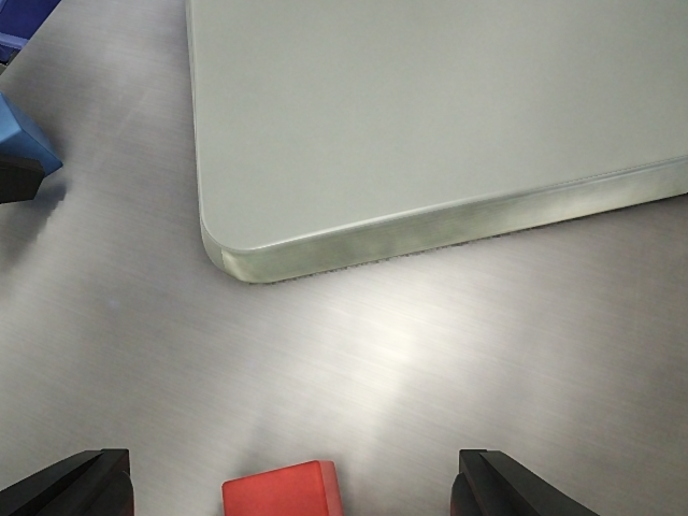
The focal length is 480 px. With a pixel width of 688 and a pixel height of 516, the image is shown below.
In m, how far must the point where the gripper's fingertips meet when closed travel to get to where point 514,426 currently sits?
0.116

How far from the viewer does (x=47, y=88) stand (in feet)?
1.023

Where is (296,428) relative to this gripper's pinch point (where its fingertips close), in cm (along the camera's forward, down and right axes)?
(9.1, 1.7, -0.9)

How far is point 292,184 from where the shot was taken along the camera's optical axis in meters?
0.232

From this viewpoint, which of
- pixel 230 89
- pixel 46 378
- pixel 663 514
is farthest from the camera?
pixel 230 89

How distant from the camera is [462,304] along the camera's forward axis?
22.1 cm

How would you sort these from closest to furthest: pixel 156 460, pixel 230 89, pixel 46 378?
pixel 156 460 < pixel 46 378 < pixel 230 89

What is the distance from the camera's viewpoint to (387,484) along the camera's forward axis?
0.196 metres

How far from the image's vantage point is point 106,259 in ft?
0.837

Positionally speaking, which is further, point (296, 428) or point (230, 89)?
point (230, 89)

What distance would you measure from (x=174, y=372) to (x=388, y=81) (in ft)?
0.593

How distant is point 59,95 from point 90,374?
0.619 ft

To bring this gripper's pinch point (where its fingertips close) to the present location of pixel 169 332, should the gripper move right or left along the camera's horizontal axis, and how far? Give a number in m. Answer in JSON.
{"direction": "left", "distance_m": 0.073}

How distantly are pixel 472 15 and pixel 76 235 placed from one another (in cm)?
24.8

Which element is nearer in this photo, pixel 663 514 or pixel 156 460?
pixel 663 514

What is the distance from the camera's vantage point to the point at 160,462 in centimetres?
21.1

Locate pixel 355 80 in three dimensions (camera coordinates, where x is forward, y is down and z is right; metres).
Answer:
(0.253, -0.094, 0.006)

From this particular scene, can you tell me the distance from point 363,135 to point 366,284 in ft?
0.242

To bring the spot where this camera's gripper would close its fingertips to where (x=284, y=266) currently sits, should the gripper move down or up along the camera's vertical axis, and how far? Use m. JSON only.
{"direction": "up", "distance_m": 0.053}

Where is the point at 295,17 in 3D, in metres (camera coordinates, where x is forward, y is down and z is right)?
(0.278, -0.139, -0.028)

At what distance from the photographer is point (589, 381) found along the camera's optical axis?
0.662 ft

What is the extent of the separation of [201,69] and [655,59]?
9.27 inches

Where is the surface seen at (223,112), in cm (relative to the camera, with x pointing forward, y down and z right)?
(25.6, -7.8, -6.5)

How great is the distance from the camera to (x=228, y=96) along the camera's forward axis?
260 millimetres

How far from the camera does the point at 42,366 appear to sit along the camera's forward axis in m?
0.236

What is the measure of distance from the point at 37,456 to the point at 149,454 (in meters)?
0.054

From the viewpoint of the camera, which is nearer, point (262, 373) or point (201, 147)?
point (262, 373)
